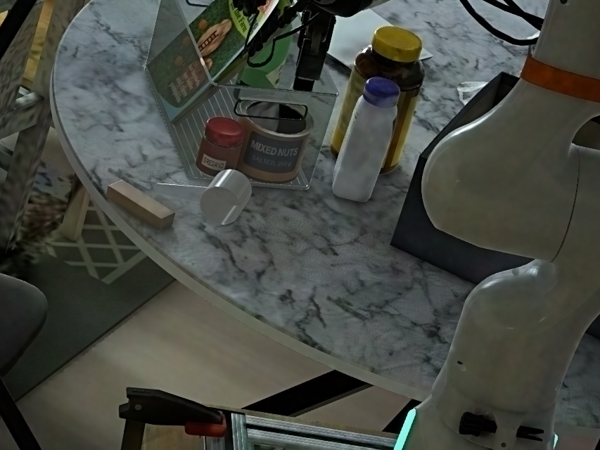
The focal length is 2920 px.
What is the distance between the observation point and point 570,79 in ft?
8.47

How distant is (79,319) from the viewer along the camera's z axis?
14.093 feet

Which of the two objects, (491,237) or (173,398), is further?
(173,398)

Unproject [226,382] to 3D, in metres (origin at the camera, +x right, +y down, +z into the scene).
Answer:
(-0.107, 0.230, 4.265)

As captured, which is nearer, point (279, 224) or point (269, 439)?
point (269, 439)

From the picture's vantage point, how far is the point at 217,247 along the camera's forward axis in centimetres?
311.9

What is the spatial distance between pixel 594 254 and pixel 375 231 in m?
0.64

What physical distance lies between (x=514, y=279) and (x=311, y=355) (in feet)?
1.22

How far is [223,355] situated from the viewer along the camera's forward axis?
4323mm

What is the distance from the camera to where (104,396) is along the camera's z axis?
13.633ft

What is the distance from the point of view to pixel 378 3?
3081mm

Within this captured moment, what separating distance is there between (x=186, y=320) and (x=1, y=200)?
332mm

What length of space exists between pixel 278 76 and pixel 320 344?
479mm

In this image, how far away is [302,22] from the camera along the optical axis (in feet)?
10.44

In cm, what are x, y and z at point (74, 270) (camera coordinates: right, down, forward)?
(-34.0, 6.9, 440.7)

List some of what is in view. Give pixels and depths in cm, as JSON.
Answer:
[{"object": "wooden block", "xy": [121, 196], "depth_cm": 313.5}, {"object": "white plastic scoop", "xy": [215, 207], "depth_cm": 315.2}, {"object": "white bottle", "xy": [356, 143], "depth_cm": 323.7}]

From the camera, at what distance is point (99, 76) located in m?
3.38

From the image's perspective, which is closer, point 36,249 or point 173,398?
point 173,398
